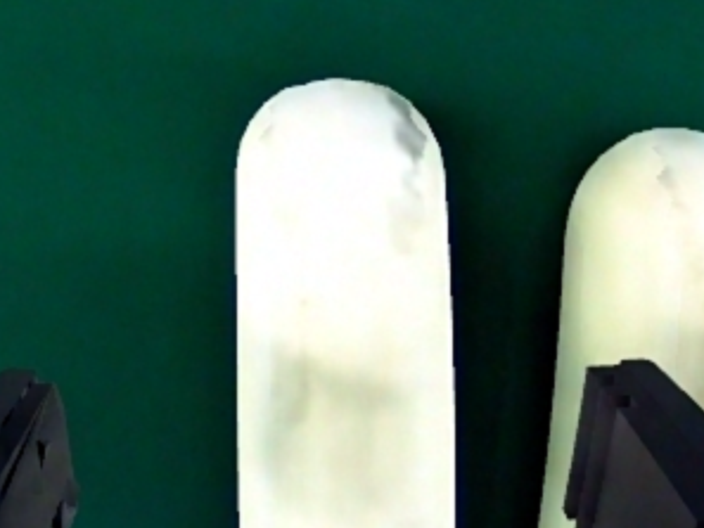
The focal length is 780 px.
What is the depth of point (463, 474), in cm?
13.3
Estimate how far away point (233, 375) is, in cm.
13.6
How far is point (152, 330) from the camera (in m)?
0.137
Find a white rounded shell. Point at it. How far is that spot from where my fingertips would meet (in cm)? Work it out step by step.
Where the fingertips would meet: pixel (330, 446), depth ≈ 7.1 cm
White rounded shell: pixel (373, 299), depth ≈ 9.2 cm
Ahead = object depth − fingertip depth = 9.2 − 7.1 = 2.1 cm
Right of the fingertips ≈ 0.7 cm
Down from the fingertips ≈ -1.4 cm
Straight-line distance = √(ahead² + right² + down²) = √(2.1² + 0.7² + (-1.4)²) = 2.6 cm
